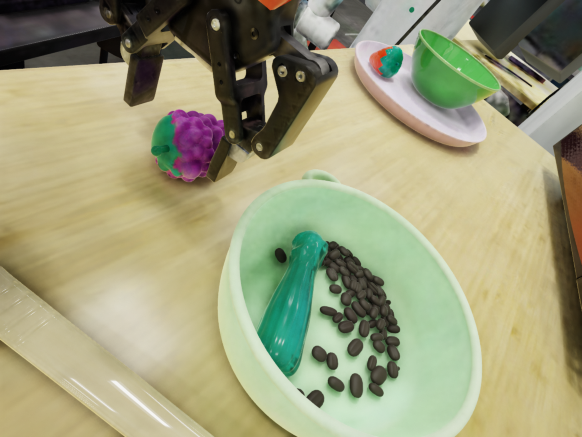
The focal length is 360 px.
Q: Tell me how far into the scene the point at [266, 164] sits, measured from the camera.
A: 12.4 inches
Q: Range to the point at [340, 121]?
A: 16.8 inches
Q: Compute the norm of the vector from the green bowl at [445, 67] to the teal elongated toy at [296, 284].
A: 18.3 inches
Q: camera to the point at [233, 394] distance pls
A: 7.3 inches
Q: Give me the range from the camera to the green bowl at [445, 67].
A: 20.7 inches
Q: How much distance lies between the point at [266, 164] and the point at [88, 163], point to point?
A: 5.4 inches
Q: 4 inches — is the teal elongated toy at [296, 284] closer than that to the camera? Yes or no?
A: No
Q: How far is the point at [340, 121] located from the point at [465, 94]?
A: 9.8 inches
